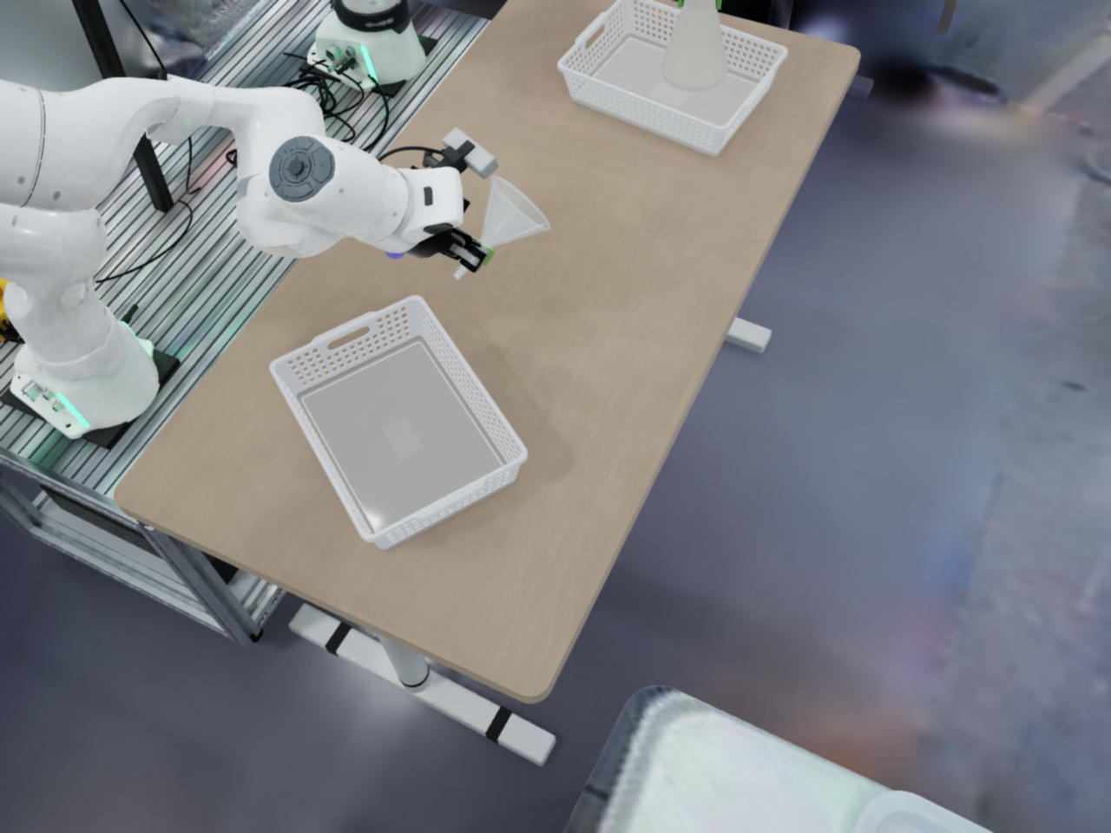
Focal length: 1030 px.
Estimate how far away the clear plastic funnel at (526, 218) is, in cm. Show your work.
Real size ≈ 8.2 cm
Edge pixels: (486, 210), (549, 223)
Apparent size = √((549 - 486)² + (223 - 210)²) = 64 px
Distance = focal length · real size / apparent size = 1030 · 8.2 / 64 = 132.0 cm
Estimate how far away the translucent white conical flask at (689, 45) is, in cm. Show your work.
Real size ≈ 8.3 cm
Edge pixels: (667, 45), (724, 45)
Apparent size = 724 - 667 = 57 px
Distance = focal length · real size / apparent size = 1030 · 8.3 / 57 = 150.0 cm
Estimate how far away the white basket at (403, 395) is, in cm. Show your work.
Real size ≈ 21.8 cm
Edge pixels: (320, 461), (476, 376)
Apparent size = √((476 - 320)² + (461 - 376)²) = 178 px
Distance = focal length · real size / apparent size = 1030 · 21.8 / 178 = 126.1 cm
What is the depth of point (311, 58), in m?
1.93
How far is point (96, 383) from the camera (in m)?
1.44
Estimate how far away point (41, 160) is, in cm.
91.8
